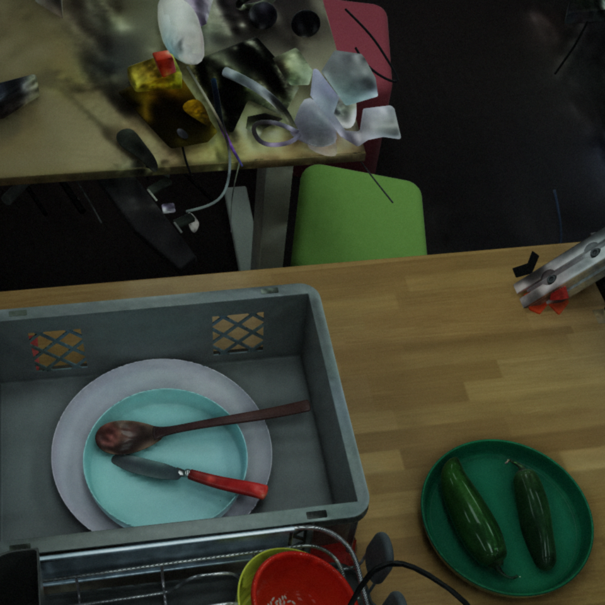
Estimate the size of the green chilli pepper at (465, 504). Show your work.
True size ≈ 13.1 cm
Edge pixels: (445, 463), (501, 575)
Apparent size = √((501 − 445)² + (575 − 463)²) = 125 px
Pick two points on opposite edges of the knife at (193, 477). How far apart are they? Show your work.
True size ≈ 18.4 cm
Edge pixels: (111, 459), (267, 493)
Apparent size = √((267 − 111)² + (493 − 459)²) = 160 px
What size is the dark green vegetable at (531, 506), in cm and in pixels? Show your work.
True size ≈ 11.8 cm
Edge pixels: (522, 465), (547, 570)
Apparent size = √((547 − 522)² + (570 − 465)²) = 108 px
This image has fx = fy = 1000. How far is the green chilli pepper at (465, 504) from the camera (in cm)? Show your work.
Distance = focal length × true size / apparent size = 1000 × 13.1 / 125 = 104.8 cm
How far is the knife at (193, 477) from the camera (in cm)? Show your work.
Distance = focal length × true size / apparent size = 1000 × 18.4 / 160 = 115.0 cm
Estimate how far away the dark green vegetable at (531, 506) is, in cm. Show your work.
Distance = focal length × true size / apparent size = 1000 × 11.8 / 108 = 109.3 cm
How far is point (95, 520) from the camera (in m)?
1.080
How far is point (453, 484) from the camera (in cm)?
108.5
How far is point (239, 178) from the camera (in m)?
2.486
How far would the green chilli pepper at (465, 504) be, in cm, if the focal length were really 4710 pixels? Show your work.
Distance = focal length × true size / apparent size = 4710 × 13.1 / 125 = 493.6 cm
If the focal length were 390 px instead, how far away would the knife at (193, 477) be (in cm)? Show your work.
Distance = focal length × true size / apparent size = 390 × 18.4 / 160 = 44.8 cm
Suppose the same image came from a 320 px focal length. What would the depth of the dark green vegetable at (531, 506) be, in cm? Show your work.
Distance = focal length × true size / apparent size = 320 × 11.8 / 108 = 35.0 cm
